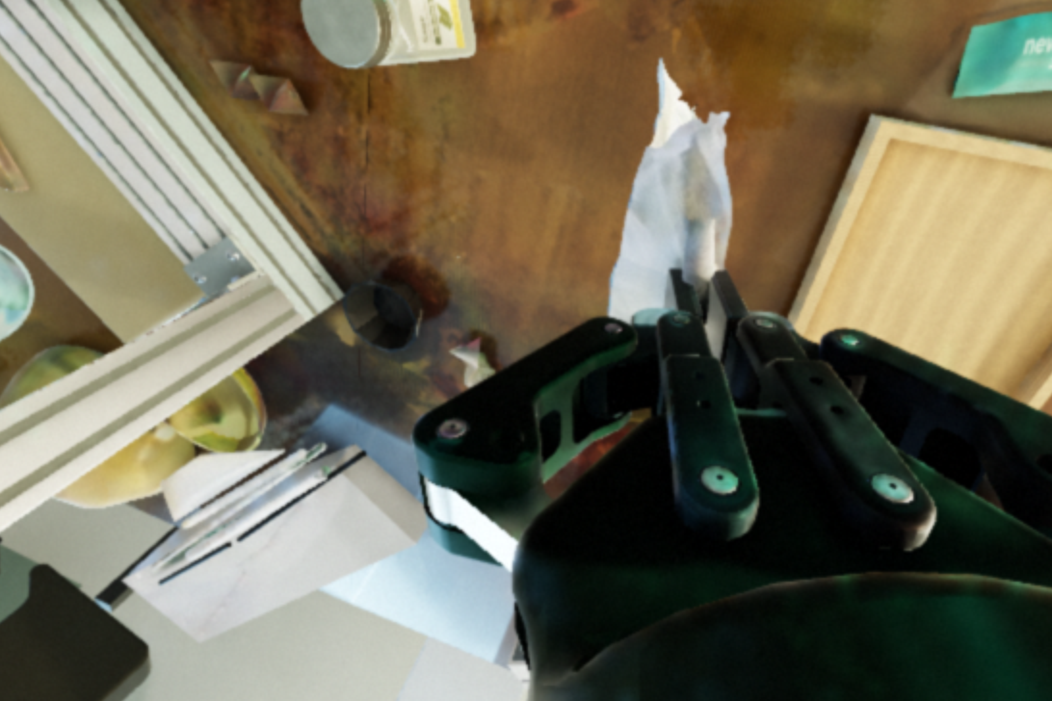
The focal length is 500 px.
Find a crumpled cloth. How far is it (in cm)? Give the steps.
Position in the image: (659, 239)
Edges: (632, 188), (732, 211)
Span in pixels = √((732 − 632)² + (211 − 188)²) = 103 px
Actual span ≈ 3.4 cm
Distance from the camera = focal length × actual span ÷ span in pixels = 500 × 3.4 ÷ 103 = 16.5 cm
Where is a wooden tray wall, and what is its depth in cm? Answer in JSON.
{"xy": [858, 187], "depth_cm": 30.3}
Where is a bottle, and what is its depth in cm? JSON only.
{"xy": [419, 35], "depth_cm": 27.5}
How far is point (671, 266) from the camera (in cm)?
16.8
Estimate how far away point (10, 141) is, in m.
0.43
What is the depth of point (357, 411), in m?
0.55
